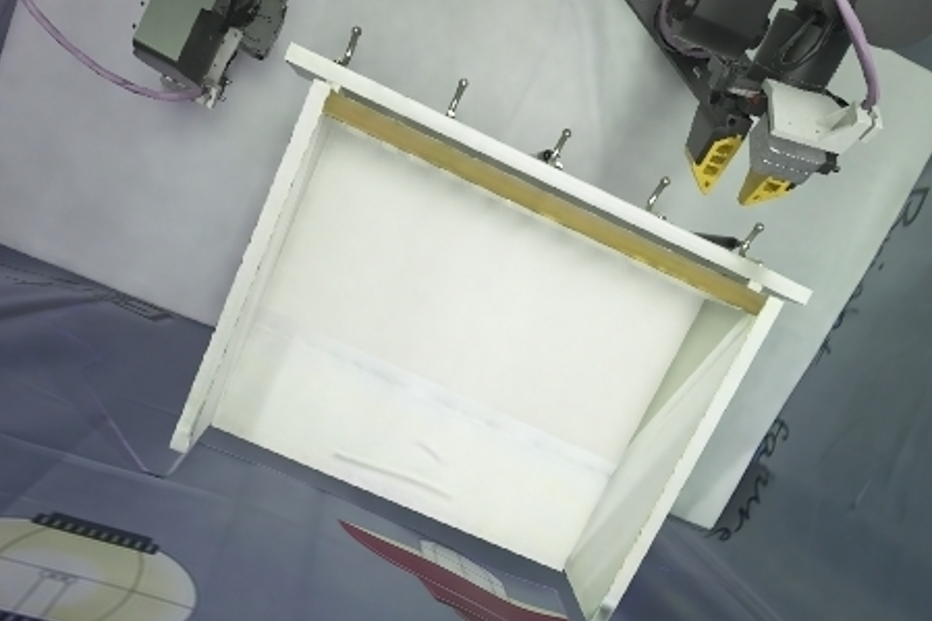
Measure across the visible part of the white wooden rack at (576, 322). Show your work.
Real span: about 32.5 cm
Edges: (253, 231), (703, 450)
Span in pixels = sqrt((703 - 253)^2 + (450 - 231)^2) = 500 px
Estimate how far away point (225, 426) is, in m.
0.53
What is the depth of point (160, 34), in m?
0.53
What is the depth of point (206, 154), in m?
0.81
